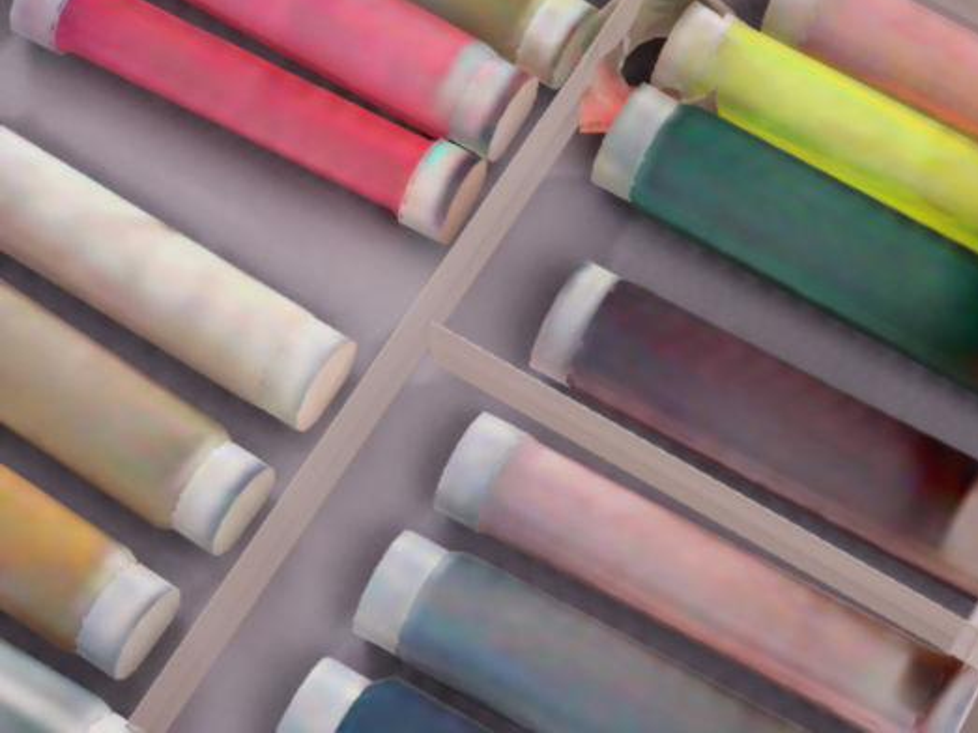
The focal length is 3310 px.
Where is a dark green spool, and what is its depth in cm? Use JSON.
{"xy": [793, 229], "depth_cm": 40.5}
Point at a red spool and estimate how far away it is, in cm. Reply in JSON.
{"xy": [266, 92], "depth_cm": 41.4}
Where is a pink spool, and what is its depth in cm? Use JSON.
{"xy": [460, 85], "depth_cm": 41.4}
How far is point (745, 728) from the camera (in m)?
0.384
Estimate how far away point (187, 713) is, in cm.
39.7
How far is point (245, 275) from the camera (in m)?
0.408
